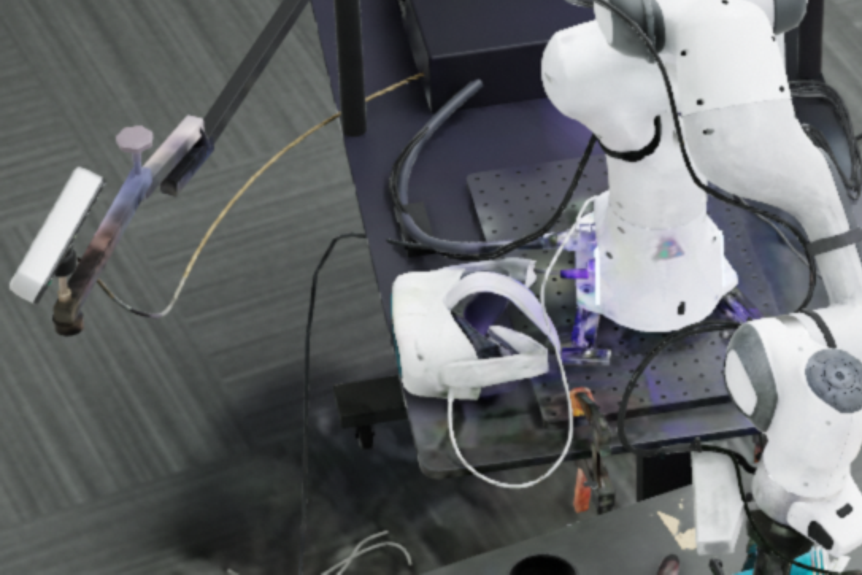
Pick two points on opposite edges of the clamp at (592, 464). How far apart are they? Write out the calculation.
Real size: about 13.0 cm
Edges: (591, 394), (594, 508)
Size in the image = sqrt((594 - 591)^2 + (508 - 394)^2) = 114 px
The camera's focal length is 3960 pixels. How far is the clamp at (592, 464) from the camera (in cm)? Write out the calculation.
Distance from the camera = focal length * real size / size in the image = 3960 * 13.0 / 114 = 451.6 cm
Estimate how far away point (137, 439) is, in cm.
555.3
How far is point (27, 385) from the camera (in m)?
5.64
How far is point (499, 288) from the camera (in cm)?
446.5
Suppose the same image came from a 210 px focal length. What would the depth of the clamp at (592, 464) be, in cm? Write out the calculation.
Distance from the camera = focal length * real size / size in the image = 210 * 13.0 / 114 = 23.9 cm
